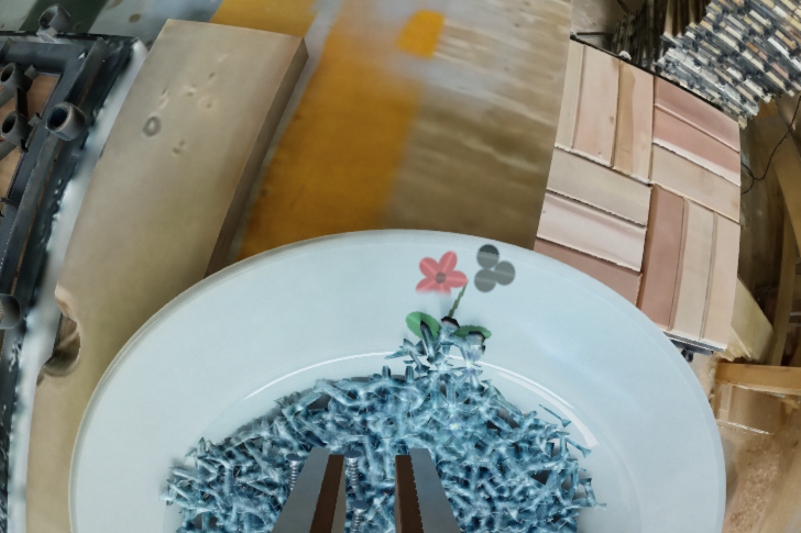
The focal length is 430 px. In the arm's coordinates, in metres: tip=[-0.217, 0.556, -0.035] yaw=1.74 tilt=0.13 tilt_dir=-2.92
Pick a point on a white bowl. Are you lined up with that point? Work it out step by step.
White bowl: at (337, 288)
Going straight down, the gripper lands at: (373, 435)
Error right in the image ≈ -0.009 m
Error up in the image ≈ 0.043 m
Image right, in the arm's axes = (cos(yaw), sin(yaw)) = (cos(1.74), sin(1.74)) = (-0.168, 0.986)
Image up, in the arm's axes = (-sin(yaw), cos(yaw)) = (-0.986, -0.168)
Move = error right × image right + error up × image up = -0.009 × (-0.168, 0.986) + 0.043 × (-0.986, -0.168) = (-0.041, -0.016) m
New position = tip + move = (-0.217, 0.556) + (-0.041, -0.016) = (-0.258, 0.540) m
Distance to move = √((-0.041)² + (-0.016)²) = 0.044 m
Lined up (within 0.02 m)? 0.044 ≥ 0.02, so no
